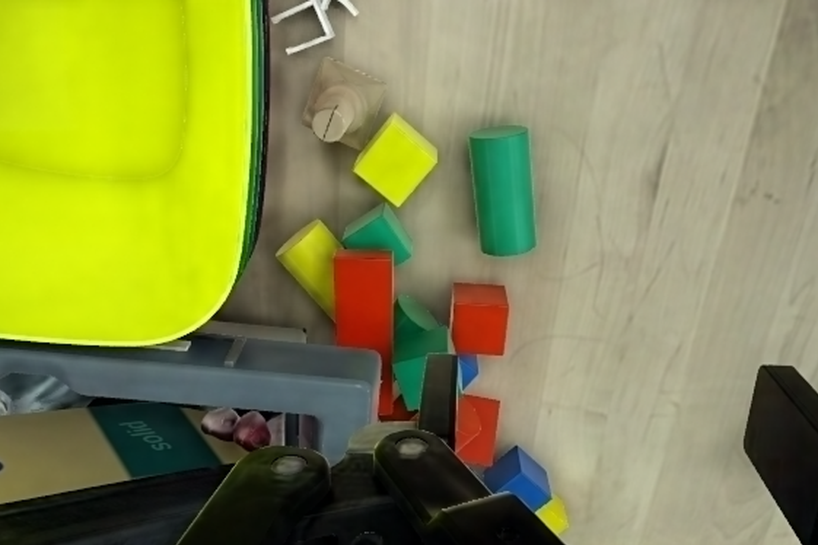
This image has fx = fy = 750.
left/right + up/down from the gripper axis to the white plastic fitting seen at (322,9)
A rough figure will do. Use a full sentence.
To center the white plastic fitting seen at (322,9) on the tool axis, the gripper moves 10 centimeters left and 8 centimeters up.
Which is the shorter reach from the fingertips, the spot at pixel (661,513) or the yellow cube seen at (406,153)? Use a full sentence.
From the fingertips, the nearer of the spot at pixel (661,513) and the yellow cube seen at (406,153) is the yellow cube seen at (406,153).
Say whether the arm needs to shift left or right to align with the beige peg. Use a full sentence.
Horizontally, the beige peg is offset from the gripper to the left.
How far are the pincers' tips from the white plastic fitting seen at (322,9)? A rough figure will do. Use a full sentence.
The gap between the jaw tips and the white plastic fitting seen at (322,9) is about 26 centimeters.
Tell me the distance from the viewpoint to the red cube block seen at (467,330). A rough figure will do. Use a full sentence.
Along the camera's viewing axis, the red cube block seen at (467,330) is 40 centimeters out.
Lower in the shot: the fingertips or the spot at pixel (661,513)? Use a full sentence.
In the shot, the spot at pixel (661,513) appears lower than the fingertips.
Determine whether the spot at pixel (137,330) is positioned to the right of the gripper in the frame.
No.
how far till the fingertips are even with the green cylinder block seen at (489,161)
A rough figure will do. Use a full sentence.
Counting only the direction the gripper points, the green cylinder block seen at (489,161) is ahead of the jaw tips by 21 centimeters.
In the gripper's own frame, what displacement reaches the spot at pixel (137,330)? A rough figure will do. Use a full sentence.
The hand-frame displacement from the fingertips to the spot at pixel (137,330) is 16 centimeters left, 4 centimeters down and 12 centimeters forward.
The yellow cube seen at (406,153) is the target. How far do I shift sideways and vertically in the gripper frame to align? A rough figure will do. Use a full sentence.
To center the yellow cube seen at (406,153) on the tool axis, the gripper moves 6 centimeters left and 2 centimeters up.
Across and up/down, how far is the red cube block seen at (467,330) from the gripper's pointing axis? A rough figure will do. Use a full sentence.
To line the gripper up with the red cube block seen at (467,330) in its own frame, it should move 3 centimeters left and 7 centimeters down.
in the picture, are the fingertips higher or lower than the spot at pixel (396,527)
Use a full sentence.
In the picture, the fingertips appear higher than the spot at pixel (396,527).
